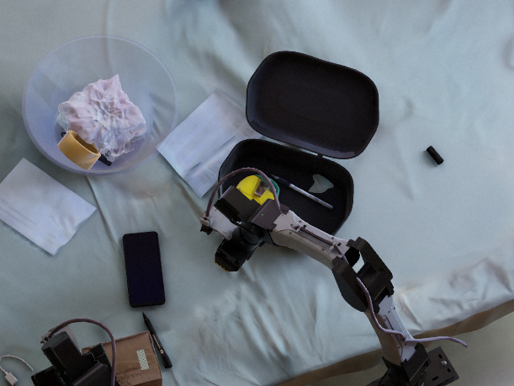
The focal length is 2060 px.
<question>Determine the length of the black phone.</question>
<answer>Judging from the image, the black phone is about 0.6 feet long.</answer>
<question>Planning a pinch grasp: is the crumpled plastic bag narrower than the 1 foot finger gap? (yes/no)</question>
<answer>yes</answer>
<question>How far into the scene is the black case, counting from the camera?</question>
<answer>The camera's distance to the black case comes out to 15.0 feet.</answer>
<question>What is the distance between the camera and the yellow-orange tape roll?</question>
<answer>Seen from the camera, the yellow-orange tape roll lies at a depth of 14.6 feet.</answer>
